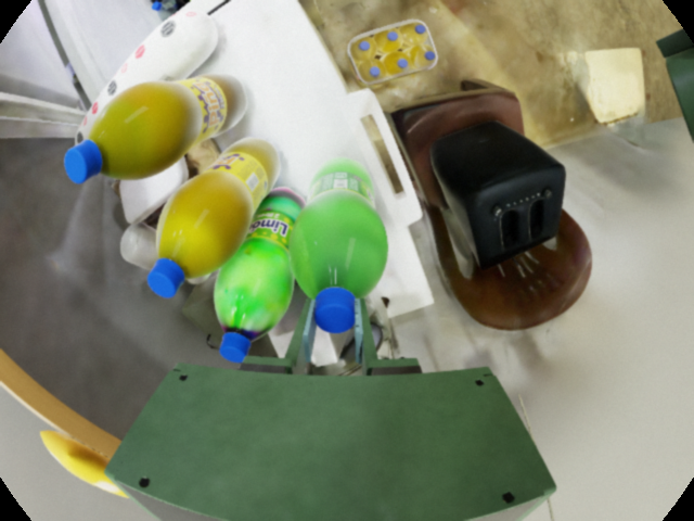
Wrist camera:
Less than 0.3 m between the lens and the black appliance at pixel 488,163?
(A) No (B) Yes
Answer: (A) No
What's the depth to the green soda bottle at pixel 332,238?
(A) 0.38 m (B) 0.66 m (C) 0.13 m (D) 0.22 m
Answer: (D) 0.22 m
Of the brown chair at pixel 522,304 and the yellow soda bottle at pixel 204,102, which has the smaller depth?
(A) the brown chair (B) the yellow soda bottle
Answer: (B) the yellow soda bottle
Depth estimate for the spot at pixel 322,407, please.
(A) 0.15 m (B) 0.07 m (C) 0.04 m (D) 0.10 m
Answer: (D) 0.10 m
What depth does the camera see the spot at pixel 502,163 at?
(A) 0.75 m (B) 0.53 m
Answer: (B) 0.53 m
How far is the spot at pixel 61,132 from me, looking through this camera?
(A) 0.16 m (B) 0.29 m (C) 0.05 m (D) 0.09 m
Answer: (B) 0.29 m
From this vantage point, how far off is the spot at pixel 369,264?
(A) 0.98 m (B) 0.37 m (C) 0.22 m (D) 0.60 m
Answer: (C) 0.22 m
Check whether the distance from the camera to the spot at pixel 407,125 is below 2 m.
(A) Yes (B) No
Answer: (A) Yes
